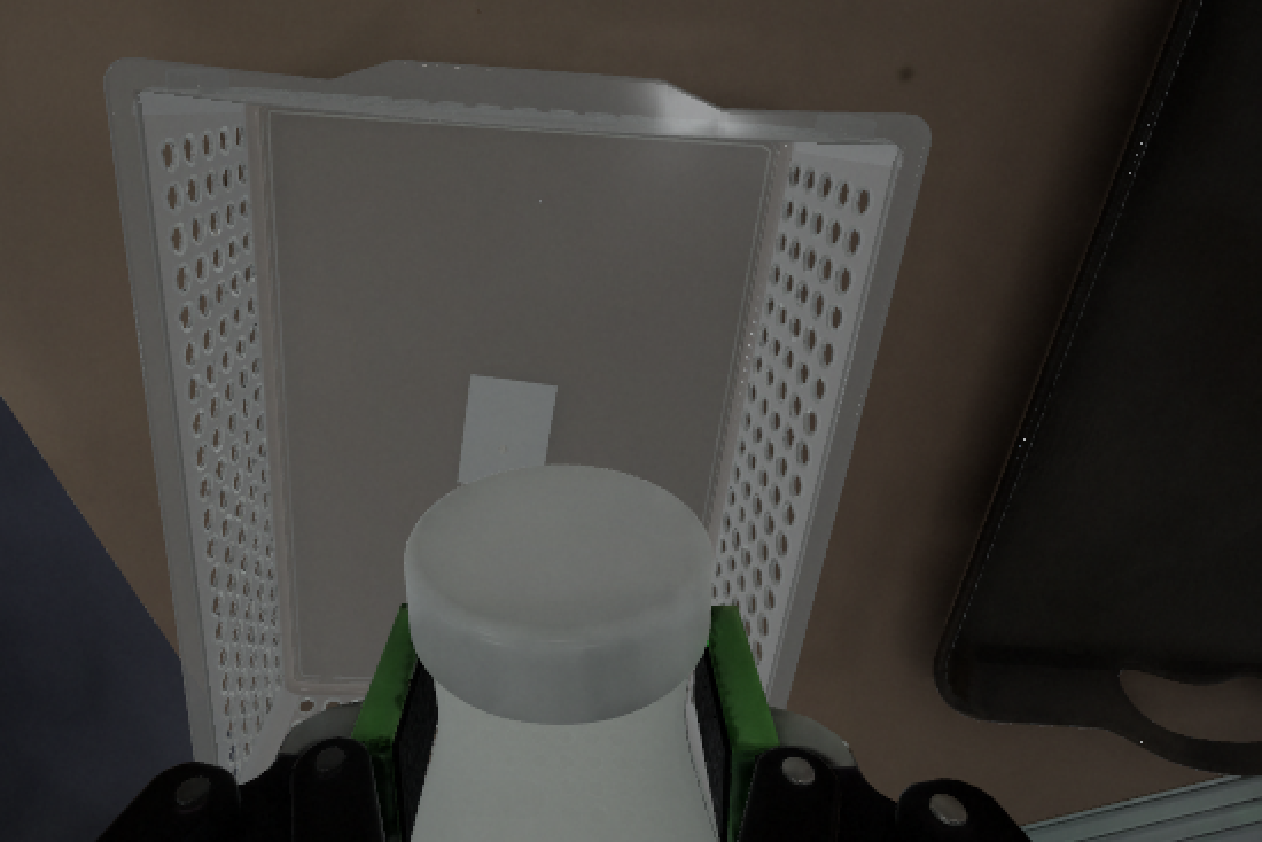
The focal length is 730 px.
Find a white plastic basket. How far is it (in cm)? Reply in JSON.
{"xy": [645, 248], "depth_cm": 27.6}
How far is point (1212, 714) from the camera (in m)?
0.37
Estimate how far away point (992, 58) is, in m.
0.26
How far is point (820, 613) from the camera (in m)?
0.34
